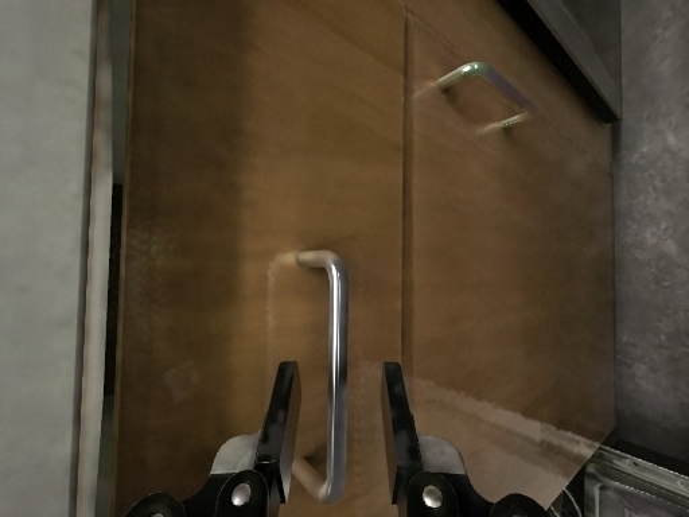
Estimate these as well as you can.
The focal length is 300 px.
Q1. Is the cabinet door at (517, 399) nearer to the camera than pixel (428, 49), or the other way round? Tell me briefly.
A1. Looks like pixel (428, 49).

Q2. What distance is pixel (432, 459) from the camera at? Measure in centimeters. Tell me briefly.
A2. I'd estimate 8.4 cm.

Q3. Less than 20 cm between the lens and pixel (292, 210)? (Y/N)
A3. Y.

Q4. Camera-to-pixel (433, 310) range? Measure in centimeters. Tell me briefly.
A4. 22.3 cm.

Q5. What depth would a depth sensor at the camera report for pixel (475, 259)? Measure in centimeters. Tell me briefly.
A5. Roughly 26.0 cm.

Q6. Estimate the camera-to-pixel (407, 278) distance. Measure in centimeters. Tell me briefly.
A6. Roughly 20.6 cm.

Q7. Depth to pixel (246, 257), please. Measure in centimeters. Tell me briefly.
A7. 13.5 cm, roughly.

